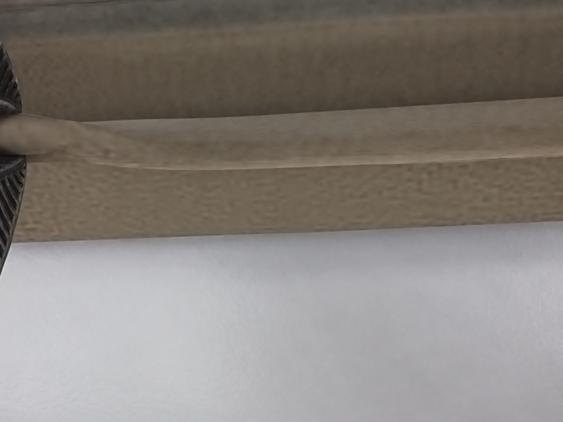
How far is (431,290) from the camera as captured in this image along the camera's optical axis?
27.0cm

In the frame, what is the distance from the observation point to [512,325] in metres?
0.272

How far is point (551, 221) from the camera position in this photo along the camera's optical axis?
253 mm

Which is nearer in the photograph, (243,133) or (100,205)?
(243,133)

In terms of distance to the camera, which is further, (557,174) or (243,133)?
(557,174)

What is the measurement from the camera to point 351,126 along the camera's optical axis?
217 mm

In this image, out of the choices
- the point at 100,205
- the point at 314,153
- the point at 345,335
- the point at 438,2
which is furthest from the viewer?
the point at 345,335

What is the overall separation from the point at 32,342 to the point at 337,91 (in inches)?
5.72

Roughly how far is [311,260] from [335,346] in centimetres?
3.4

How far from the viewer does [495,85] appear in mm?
242

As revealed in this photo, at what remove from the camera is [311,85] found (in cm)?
24.6

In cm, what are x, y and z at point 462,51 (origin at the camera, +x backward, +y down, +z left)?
(-23.9, -4.8, -5.5)

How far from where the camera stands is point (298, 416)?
11.42 inches

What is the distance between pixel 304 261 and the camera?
10.67 inches

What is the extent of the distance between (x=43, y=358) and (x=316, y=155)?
0.150 metres

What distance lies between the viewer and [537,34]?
0.236 meters

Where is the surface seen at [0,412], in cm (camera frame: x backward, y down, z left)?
(-30.1, 7.7, 10.7)

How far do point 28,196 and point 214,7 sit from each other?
8.6cm

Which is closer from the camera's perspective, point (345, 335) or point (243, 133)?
point (243, 133)

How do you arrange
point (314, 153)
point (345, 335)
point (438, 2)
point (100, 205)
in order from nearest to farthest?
point (314, 153)
point (438, 2)
point (100, 205)
point (345, 335)

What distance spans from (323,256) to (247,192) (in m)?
0.038

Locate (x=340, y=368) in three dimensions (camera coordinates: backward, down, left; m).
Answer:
(-0.282, 0.056, -0.021)

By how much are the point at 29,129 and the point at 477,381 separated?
17.7 cm
